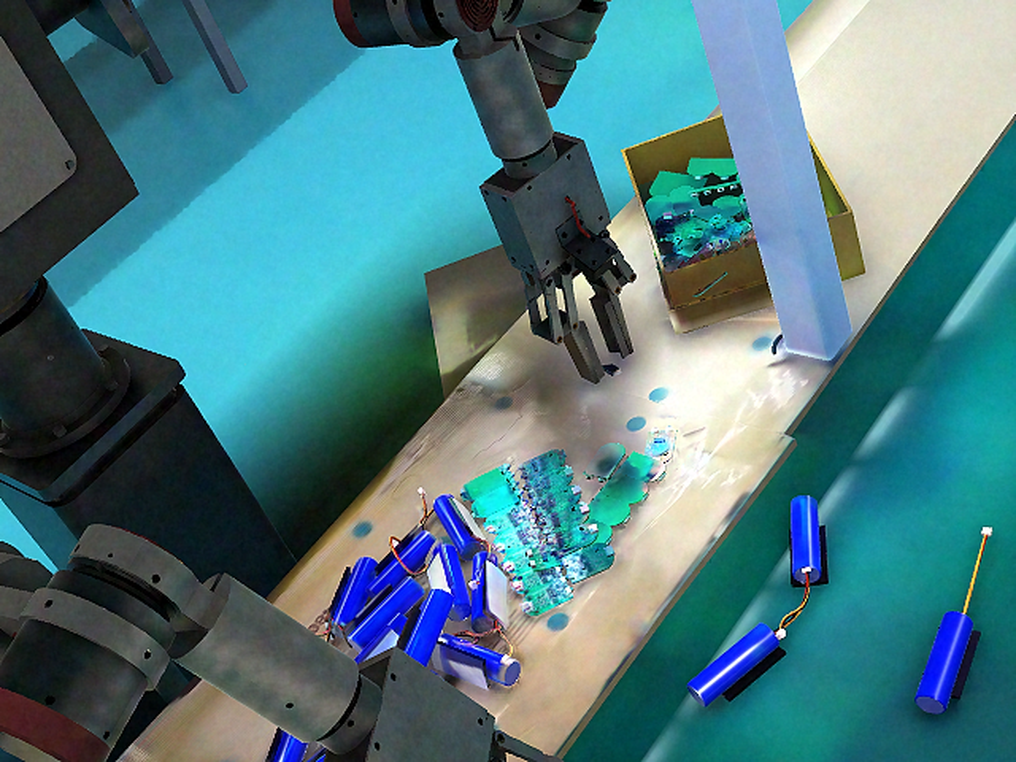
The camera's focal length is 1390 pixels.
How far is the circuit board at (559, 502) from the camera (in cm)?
111.7
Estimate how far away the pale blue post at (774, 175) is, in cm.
100.6
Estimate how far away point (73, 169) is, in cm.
112.4
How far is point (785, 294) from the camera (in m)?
1.11
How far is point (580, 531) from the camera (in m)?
1.07
